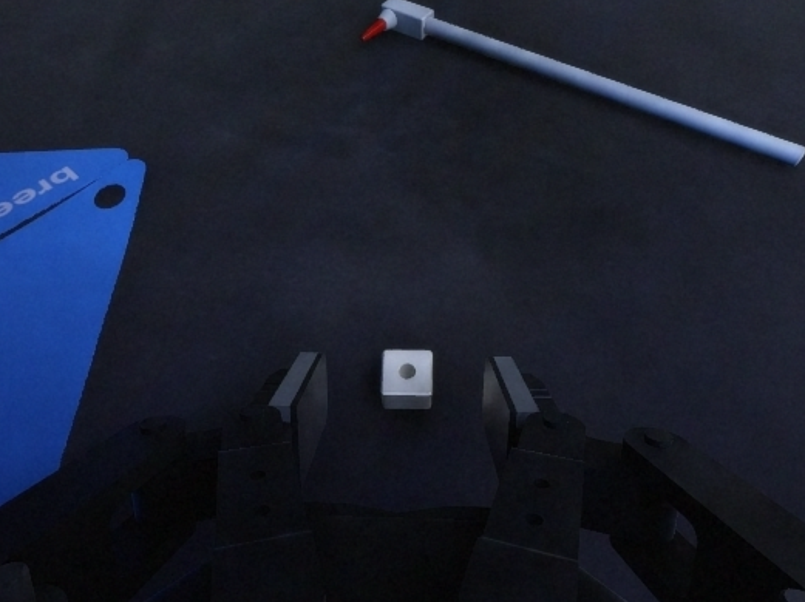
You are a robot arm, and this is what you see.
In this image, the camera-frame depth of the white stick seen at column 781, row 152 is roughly 239 mm.
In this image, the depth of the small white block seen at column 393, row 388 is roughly 171 mm.
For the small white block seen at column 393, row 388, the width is 17 mm.
